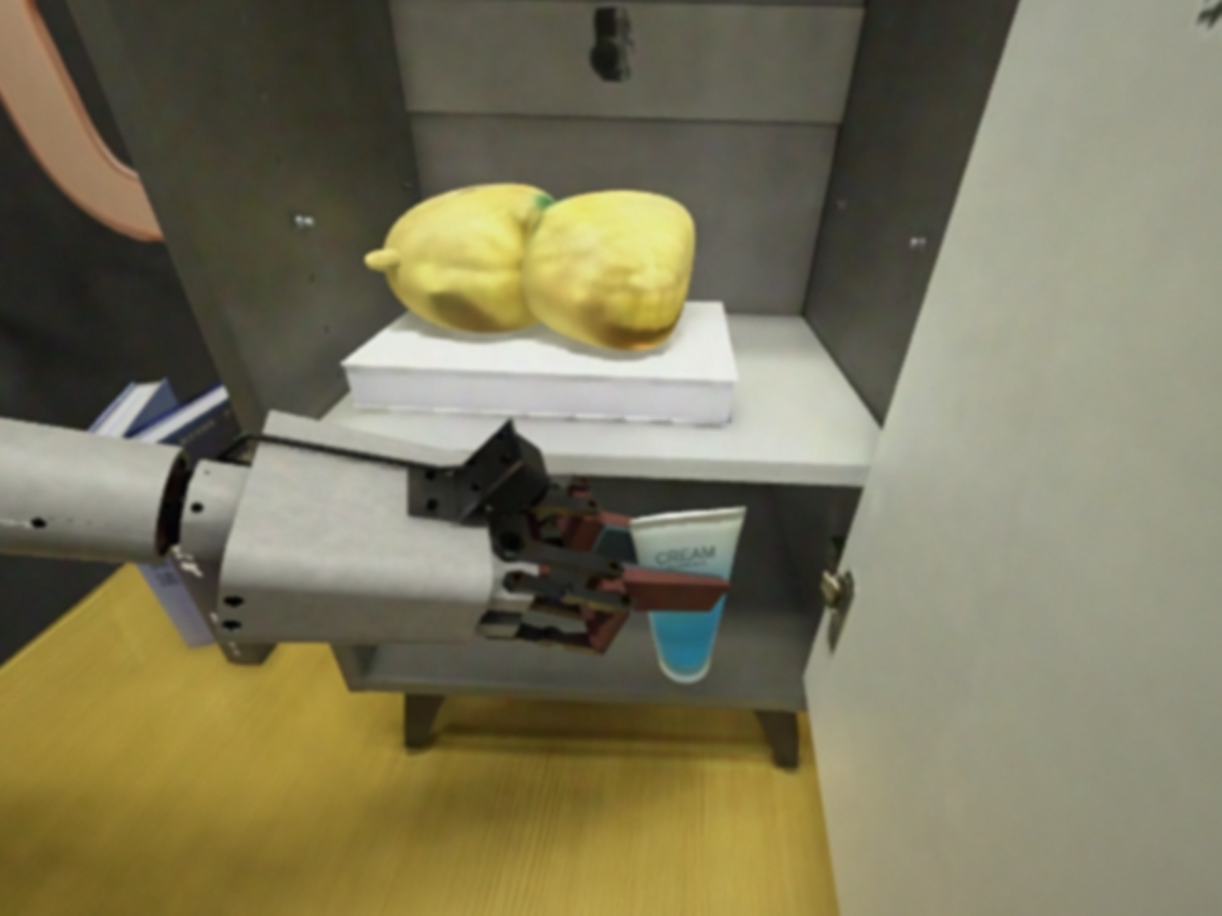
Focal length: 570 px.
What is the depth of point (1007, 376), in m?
0.200
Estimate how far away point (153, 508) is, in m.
0.174
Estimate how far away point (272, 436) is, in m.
0.201
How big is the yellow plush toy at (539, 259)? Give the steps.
Real size: about 20.3 cm
Edge pixels: (386, 241), (689, 278)
Size in the image = sqrt((689 - 386)^2 + (278 - 241)^2) = 305 px
